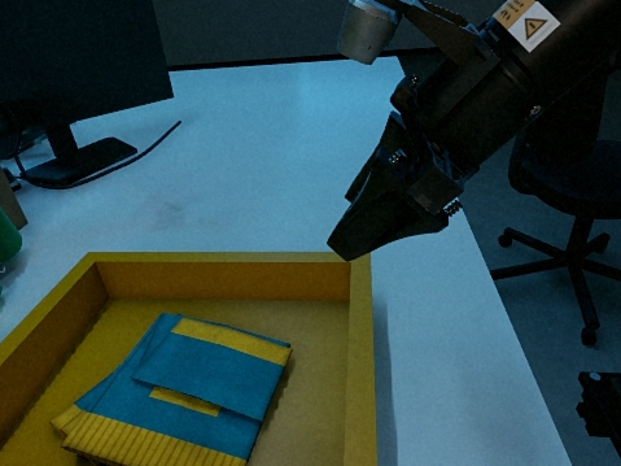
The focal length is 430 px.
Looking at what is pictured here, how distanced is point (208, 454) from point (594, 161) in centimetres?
156.3

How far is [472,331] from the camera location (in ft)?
1.508

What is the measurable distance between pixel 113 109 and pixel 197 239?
60.0 cm

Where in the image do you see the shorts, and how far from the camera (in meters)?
(195, 416), 0.368 meters

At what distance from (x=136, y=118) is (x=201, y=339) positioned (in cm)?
110.3

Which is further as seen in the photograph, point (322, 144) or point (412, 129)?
point (322, 144)

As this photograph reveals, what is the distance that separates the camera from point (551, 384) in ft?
4.173

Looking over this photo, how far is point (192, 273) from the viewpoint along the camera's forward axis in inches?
20.03

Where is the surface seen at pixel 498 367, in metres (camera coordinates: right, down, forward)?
(0.181, 0.131, 0.416)

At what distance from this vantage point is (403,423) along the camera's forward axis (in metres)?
0.370

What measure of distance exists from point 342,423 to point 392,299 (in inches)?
7.19

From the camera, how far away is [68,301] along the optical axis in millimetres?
465

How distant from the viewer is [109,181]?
90.1 centimetres

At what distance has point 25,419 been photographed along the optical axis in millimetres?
390

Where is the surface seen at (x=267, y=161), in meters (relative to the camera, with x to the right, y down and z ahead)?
(-0.094, -0.154, 0.932)

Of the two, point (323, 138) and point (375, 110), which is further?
point (375, 110)

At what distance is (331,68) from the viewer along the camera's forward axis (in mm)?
1794

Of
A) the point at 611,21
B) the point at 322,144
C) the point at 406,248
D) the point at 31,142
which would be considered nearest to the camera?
the point at 611,21
